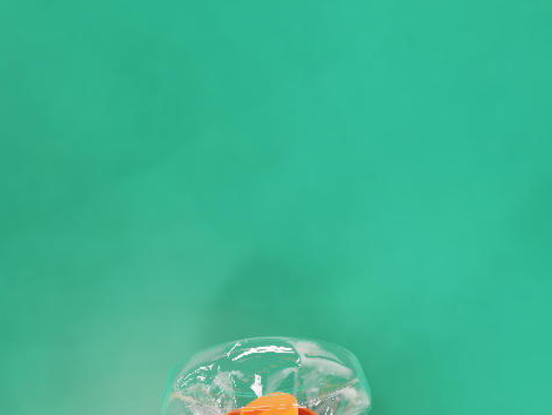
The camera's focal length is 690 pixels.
The picture puts the point at <235, 142> at a depth of 24 cm.
In camera coordinates, the point at <372, 275> has a depth of 26 cm.
The point at <441, 94> has a depth from the camera of 26 cm.
The scene depth at the point at <128, 409> is 24 cm.
The point at <193, 138> has a depth from the camera of 24 cm.
